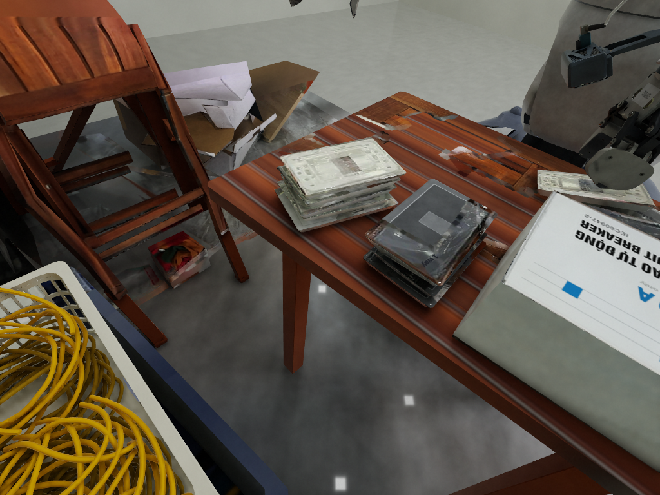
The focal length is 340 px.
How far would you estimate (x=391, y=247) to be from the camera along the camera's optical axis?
13.16 inches

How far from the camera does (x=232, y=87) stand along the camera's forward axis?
3.622 ft

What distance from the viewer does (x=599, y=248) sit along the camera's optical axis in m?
0.30

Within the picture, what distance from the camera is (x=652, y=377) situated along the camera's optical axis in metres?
0.23

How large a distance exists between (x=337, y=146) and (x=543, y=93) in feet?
1.36

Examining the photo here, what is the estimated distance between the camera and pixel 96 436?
0.41 meters

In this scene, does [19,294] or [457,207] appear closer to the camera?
[457,207]

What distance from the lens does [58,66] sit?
0.61m

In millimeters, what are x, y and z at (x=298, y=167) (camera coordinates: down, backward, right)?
(-90, -386, -35)

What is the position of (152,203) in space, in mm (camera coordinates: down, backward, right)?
(-115, -894, -462)

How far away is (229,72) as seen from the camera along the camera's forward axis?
3.718ft

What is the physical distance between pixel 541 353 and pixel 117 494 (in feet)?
1.38

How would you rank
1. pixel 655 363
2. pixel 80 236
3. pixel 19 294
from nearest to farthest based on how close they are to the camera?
pixel 655 363
pixel 19 294
pixel 80 236

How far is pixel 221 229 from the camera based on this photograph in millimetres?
914

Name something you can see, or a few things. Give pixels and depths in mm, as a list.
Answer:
- folding wooden chair (78, 55): 628 mm
- white packet (312, 170): 384 mm
- loose yellow wire (52, 306): 421 mm
- grey packet (457, 221): 369 mm
- yellow cable coil (46, 477): 357 mm

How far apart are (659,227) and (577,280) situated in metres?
0.25

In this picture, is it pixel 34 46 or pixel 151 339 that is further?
pixel 151 339

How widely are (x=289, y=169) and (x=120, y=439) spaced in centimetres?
32.4
